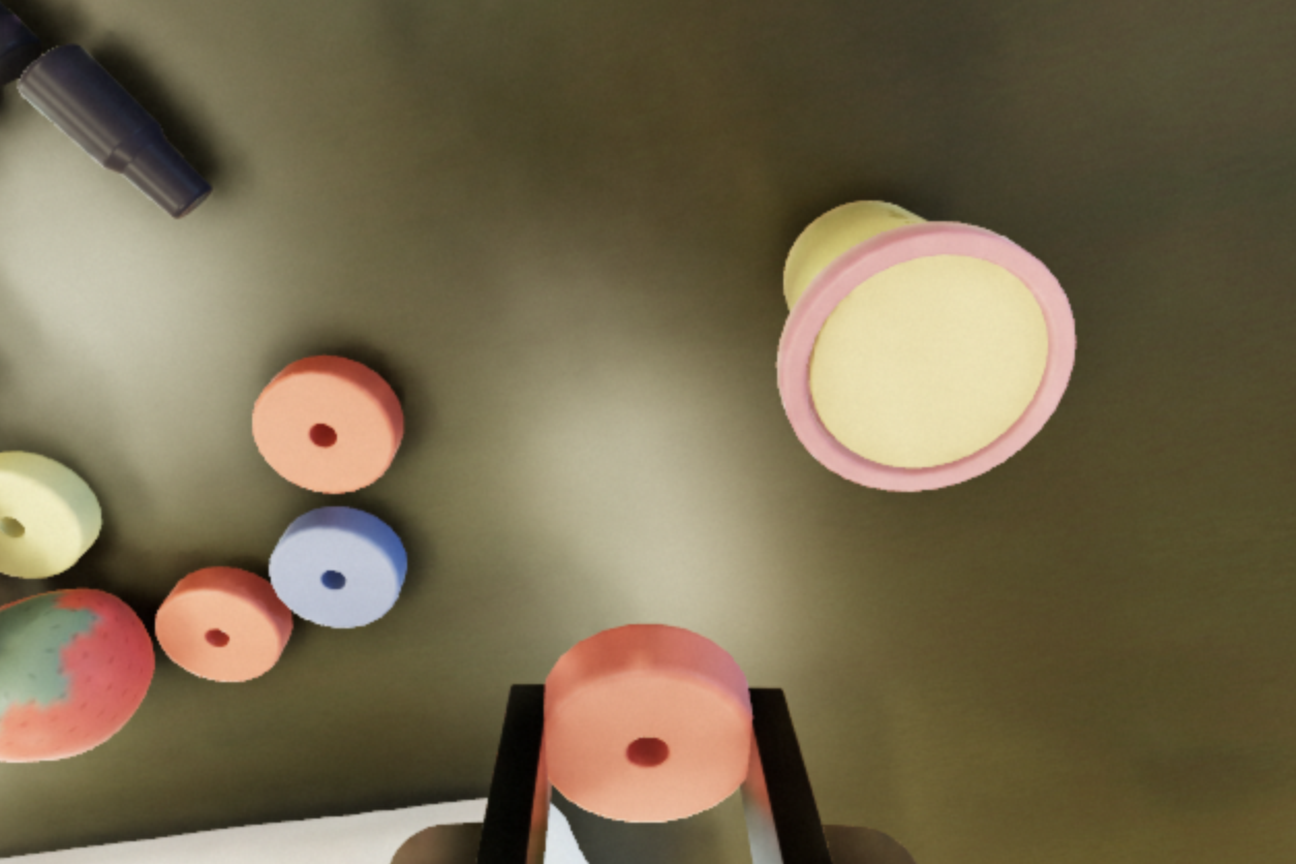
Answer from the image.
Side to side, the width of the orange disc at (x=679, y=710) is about 3.3 cm.
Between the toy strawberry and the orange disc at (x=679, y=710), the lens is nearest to the orange disc.
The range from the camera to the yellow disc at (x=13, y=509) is 21.5 cm.
